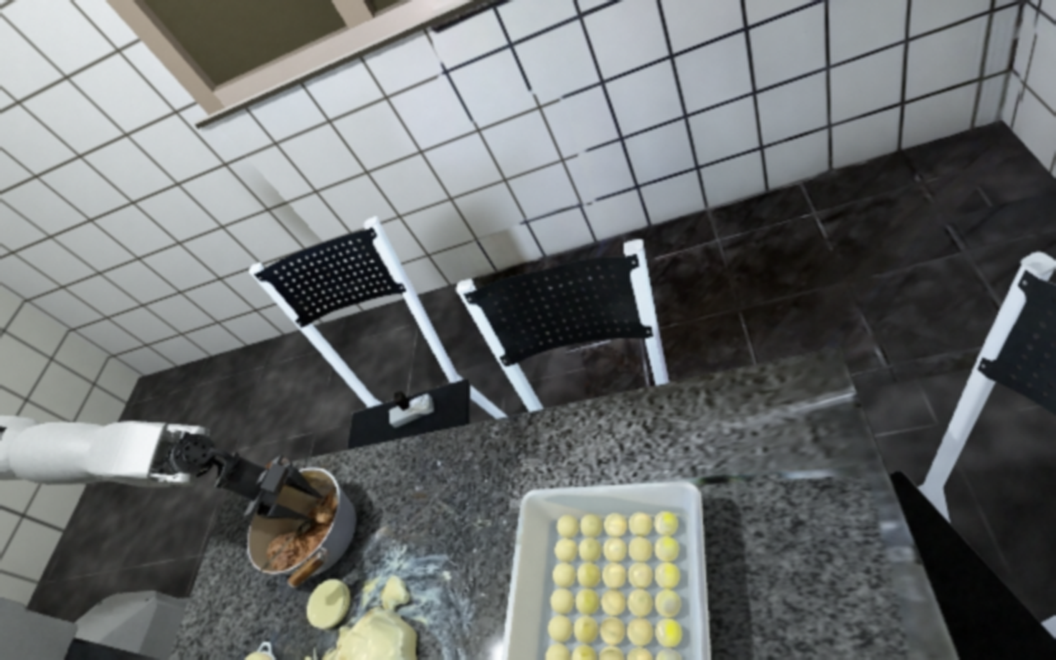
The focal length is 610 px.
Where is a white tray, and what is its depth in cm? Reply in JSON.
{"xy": [522, 632], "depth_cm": 83.8}
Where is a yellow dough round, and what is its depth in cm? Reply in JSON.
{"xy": [330, 606], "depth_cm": 100.9}
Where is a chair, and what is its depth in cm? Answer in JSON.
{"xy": [378, 428], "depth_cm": 166.2}
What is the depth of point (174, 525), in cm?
231.6
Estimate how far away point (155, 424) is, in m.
0.997
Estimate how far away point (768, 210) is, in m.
2.121
